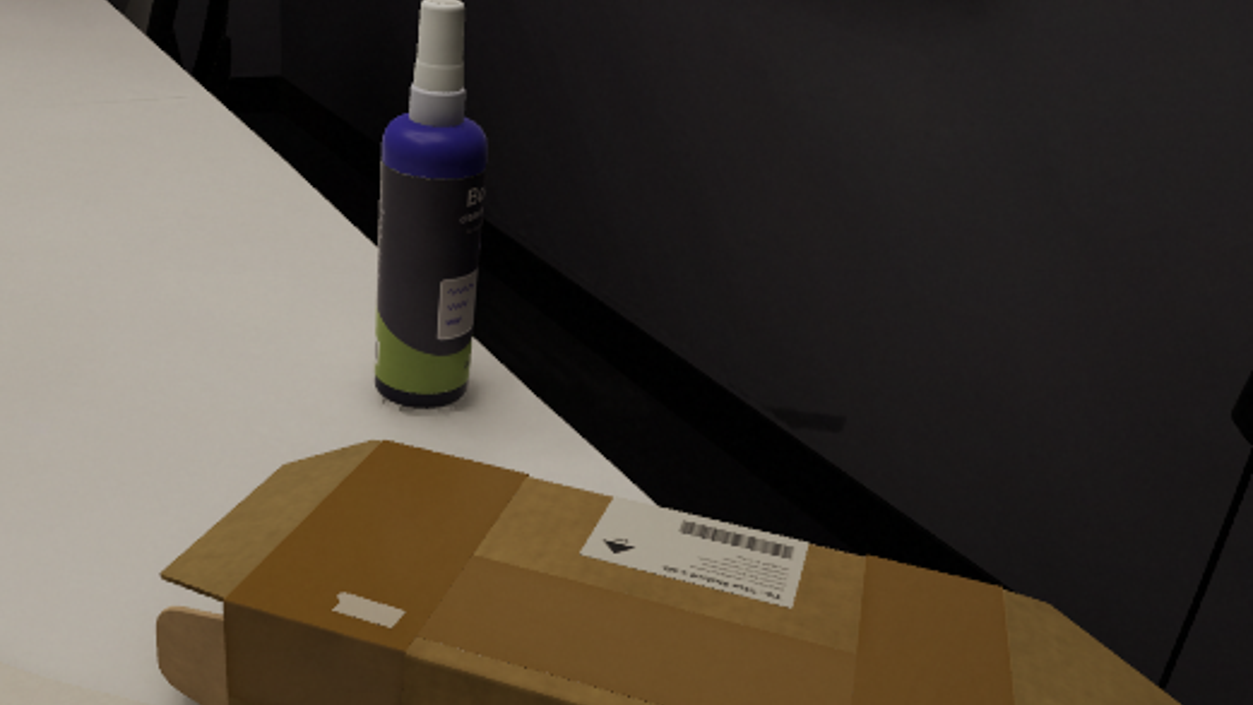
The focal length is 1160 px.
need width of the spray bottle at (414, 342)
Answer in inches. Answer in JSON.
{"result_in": 1.9}
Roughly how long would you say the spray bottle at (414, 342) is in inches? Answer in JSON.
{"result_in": 5.5}
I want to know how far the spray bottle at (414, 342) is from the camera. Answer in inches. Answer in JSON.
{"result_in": 22.4}
